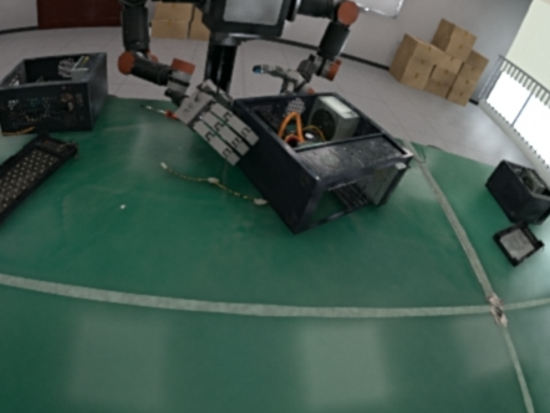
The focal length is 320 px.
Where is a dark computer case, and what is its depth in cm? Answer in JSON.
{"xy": [269, 163], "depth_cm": 80.5}
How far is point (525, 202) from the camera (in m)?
1.05
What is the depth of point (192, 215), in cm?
78.0
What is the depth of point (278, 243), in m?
0.78
